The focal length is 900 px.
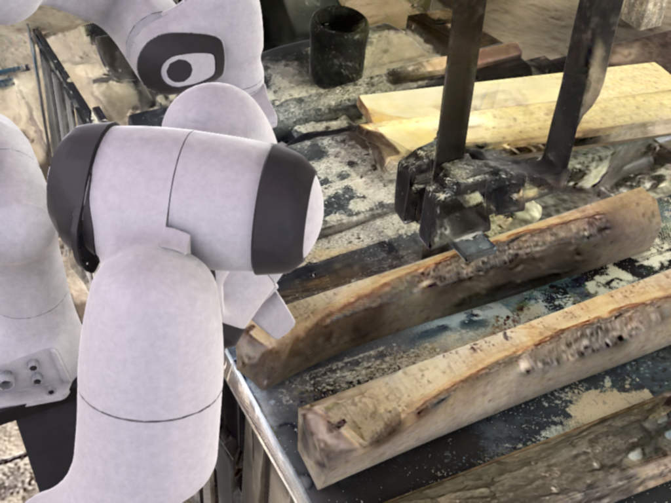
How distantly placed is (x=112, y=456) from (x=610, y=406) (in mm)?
927

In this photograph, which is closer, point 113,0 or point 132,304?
point 132,304

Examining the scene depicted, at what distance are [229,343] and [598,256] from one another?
78.9 centimetres

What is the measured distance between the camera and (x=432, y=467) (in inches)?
50.38

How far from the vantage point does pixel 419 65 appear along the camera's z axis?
6.292 feet

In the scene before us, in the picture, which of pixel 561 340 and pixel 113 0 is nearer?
pixel 113 0

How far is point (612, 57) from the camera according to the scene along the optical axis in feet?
7.136

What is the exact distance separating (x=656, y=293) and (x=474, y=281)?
0.929 feet

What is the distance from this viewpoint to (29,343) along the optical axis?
127.7 cm

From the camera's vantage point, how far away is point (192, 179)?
2.194ft

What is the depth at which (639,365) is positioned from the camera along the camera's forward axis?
143.8 cm

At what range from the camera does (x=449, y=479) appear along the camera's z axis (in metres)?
1.245

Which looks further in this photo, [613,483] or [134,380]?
[613,483]

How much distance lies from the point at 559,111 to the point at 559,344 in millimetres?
371

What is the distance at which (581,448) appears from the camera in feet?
4.137

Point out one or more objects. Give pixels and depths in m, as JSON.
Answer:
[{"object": "dark cylindrical container", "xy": [343, 43], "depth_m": 1.917}, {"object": "band saw", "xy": [447, 212], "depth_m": 1.352}, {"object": "pale wooden plank", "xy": [487, 370], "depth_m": 1.270}]

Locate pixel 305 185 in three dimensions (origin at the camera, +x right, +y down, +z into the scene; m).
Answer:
(-0.023, -0.051, 0.682)

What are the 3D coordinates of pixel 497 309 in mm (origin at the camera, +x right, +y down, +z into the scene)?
(275, 98, 1520)
